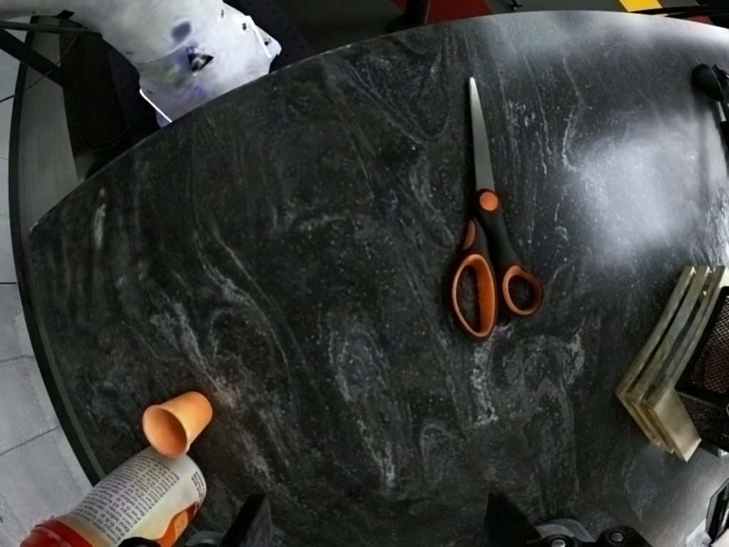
- the black pen holder seen at <698, 392> left/right of gripper: right
- the small orange cup seen at <166, 418> left/right of gripper: left
- the scissors seen at <485, 217> left/right of gripper: right
- the small wooden crate seen at <676, 422> left/right of gripper: right
- the spot at <581, 416> left/right of gripper: right
- the spot at <630, 186> left/right of gripper: right
- tip-to-spot at <203, 357> offset (millimeters; use signs: + is left and down and forward): 134, -41, 120
